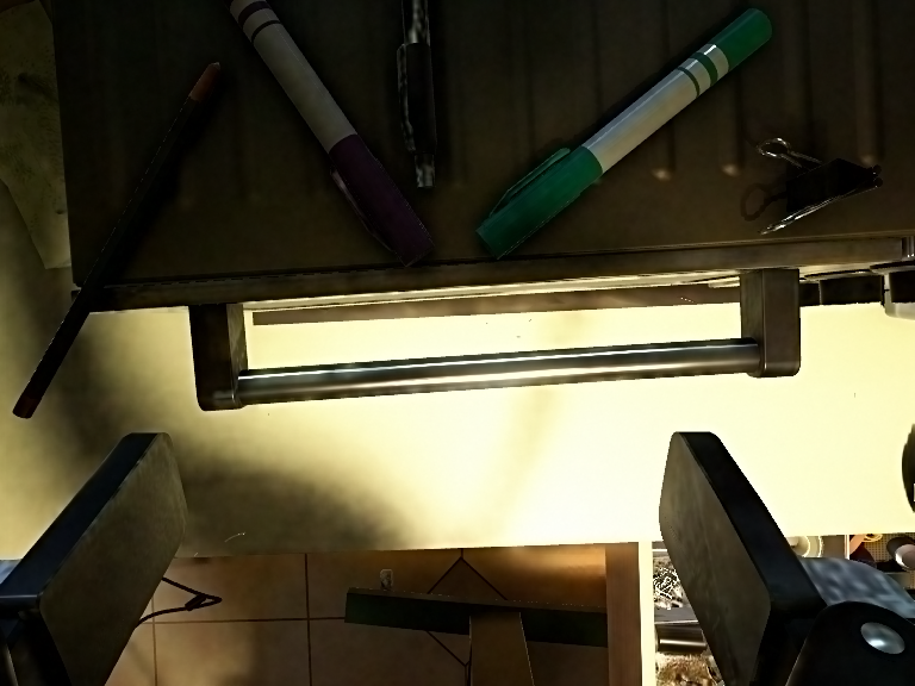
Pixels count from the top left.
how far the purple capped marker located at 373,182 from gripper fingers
Approximately 15.1 cm.
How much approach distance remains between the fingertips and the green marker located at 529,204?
About 14.4 cm along the axis.
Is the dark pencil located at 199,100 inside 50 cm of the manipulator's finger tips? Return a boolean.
True
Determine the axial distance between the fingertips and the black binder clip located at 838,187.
Looks like 12.7 cm.
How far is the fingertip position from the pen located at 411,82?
Estimated at 17.6 cm.
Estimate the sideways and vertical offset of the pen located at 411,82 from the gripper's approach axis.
You'd move 1.2 cm to the left and 5.1 cm up.
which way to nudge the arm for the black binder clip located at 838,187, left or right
right
